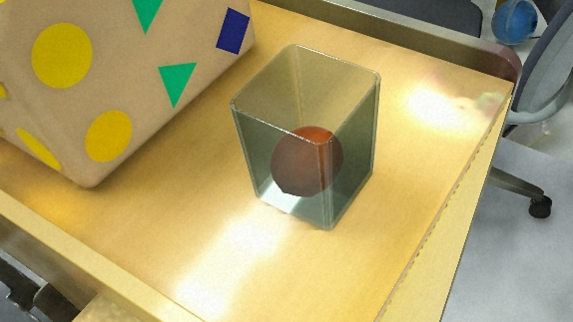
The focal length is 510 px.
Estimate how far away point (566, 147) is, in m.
1.620
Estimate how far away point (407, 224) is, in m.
0.295
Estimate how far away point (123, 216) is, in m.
0.311
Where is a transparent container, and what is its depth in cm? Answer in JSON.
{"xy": [304, 81], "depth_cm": 29.7}
